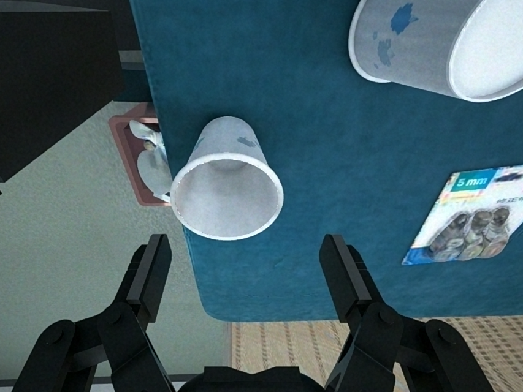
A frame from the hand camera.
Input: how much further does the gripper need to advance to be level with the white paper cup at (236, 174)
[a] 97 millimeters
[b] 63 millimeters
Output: a
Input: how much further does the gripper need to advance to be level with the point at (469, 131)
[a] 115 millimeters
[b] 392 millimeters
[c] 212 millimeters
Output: a
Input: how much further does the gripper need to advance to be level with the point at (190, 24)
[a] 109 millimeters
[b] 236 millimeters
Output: a
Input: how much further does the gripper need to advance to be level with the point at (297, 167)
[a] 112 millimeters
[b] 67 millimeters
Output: a
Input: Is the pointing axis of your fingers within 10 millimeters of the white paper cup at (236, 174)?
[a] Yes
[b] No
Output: b
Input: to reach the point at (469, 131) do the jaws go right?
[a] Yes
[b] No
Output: a
